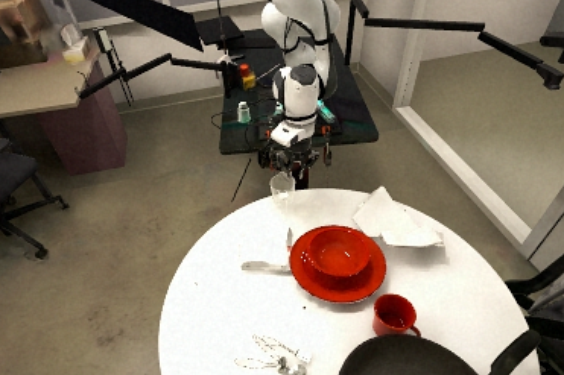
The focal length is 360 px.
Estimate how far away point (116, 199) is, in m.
2.44
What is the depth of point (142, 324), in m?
1.78
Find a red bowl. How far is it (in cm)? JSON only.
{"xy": [347, 260], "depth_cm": 102.8}
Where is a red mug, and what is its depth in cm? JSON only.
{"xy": [394, 313], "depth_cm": 91.7}
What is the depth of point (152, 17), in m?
2.02
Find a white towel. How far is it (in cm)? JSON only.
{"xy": [389, 216], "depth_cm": 111.0}
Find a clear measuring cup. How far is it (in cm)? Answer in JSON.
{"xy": [282, 185], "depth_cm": 124.6}
